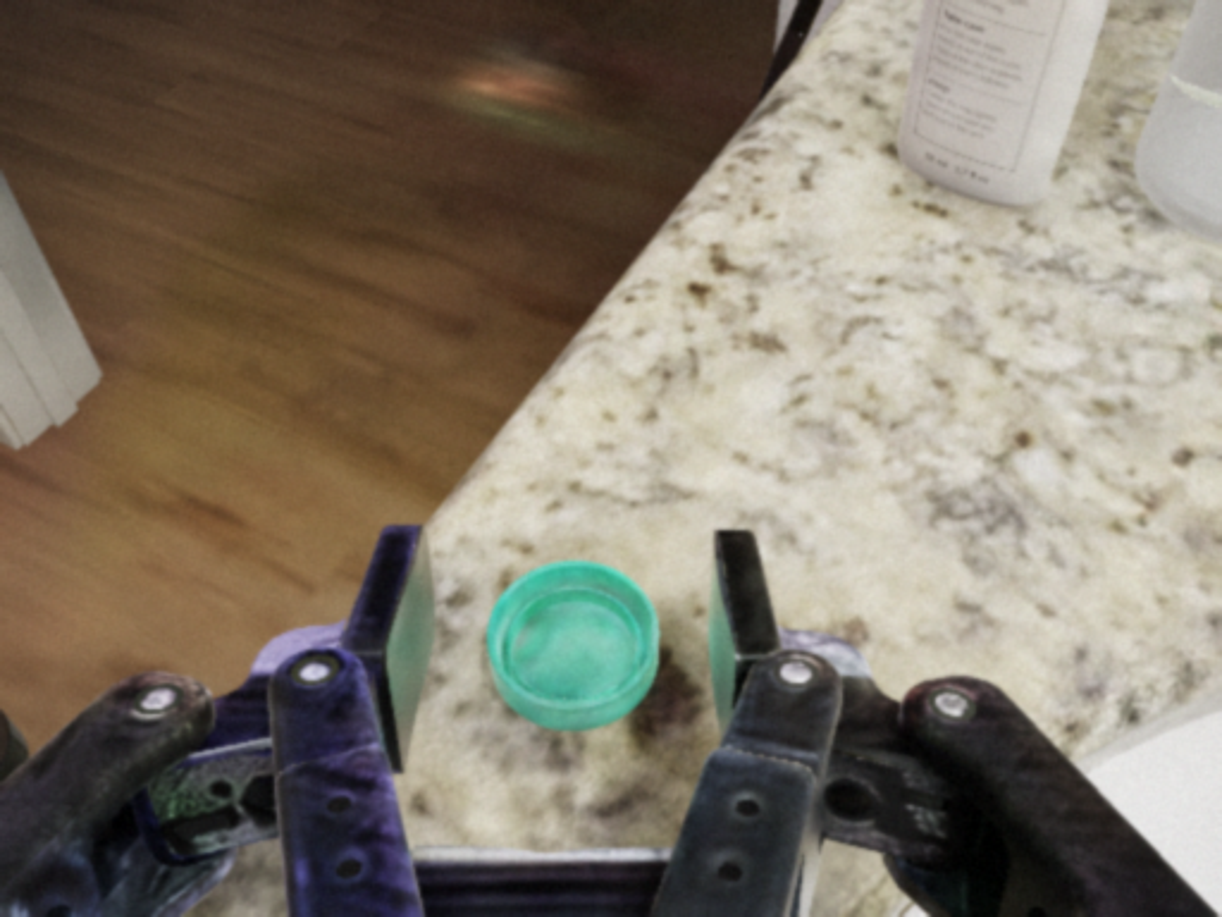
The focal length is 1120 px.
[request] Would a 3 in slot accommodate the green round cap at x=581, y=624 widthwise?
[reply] Yep.
